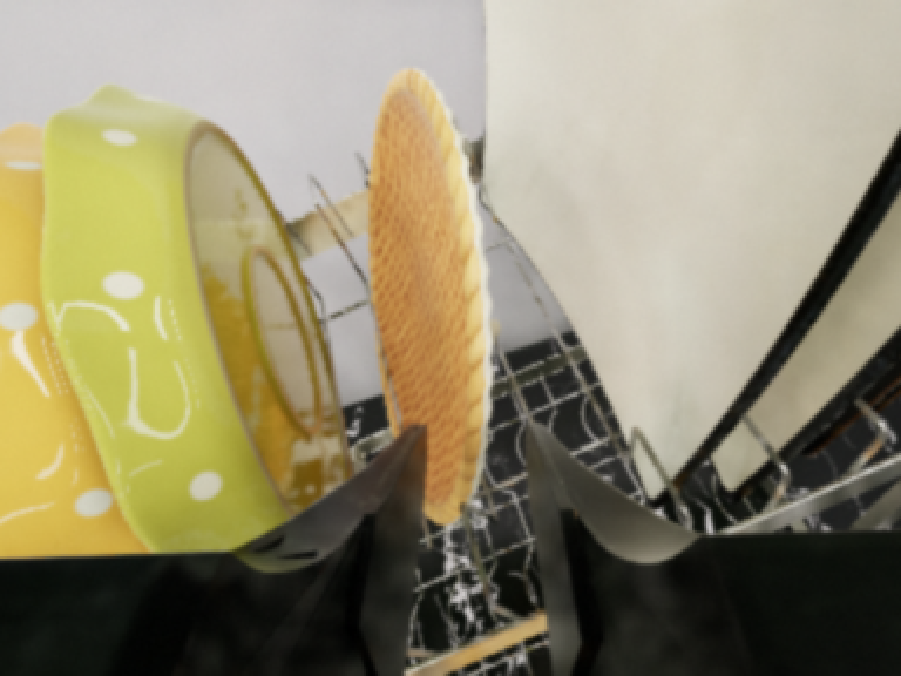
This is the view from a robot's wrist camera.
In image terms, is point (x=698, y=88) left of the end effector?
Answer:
no
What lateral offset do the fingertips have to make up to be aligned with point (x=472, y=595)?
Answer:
1.8 cm left
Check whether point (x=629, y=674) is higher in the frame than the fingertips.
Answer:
no
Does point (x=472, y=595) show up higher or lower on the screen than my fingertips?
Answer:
lower
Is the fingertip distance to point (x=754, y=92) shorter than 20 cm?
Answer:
yes
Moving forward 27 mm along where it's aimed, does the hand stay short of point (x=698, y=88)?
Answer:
yes
